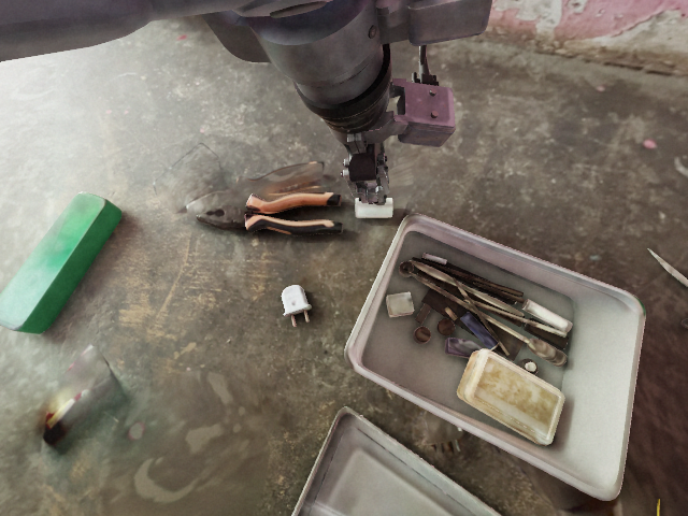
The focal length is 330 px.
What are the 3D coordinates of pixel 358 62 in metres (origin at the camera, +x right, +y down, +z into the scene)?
(0.008, -0.109, 0.183)

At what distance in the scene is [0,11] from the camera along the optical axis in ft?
0.248

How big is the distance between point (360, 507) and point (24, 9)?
1.420ft

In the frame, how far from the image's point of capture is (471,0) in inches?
6.25

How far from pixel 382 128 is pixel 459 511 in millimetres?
385

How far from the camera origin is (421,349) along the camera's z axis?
404mm

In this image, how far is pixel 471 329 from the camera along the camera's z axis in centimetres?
39.7

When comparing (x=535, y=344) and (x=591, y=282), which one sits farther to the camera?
(x=535, y=344)

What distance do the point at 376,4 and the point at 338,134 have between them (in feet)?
0.354

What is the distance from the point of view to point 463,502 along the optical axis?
1.122 ft

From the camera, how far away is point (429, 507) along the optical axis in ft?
1.131

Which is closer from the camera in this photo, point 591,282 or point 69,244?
point 591,282

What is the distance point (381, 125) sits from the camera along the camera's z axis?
0.826 feet

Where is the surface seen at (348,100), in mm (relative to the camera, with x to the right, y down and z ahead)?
(3, -103, 215)

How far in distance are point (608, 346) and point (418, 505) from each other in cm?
25.6

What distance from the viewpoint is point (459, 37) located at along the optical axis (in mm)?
179

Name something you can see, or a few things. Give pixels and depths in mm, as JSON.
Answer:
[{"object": "white plug", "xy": [291, 296], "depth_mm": 427}, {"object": "beige hinged box", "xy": [529, 393], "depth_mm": 346}, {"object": "long green box", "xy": [41, 270], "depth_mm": 441}, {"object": "long thin utensil", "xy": [547, 353], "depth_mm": 375}, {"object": "pale block", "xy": [404, 301], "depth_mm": 407}, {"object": "purple block", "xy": [460, 347], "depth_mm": 385}]

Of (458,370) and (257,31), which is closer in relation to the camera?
(257,31)
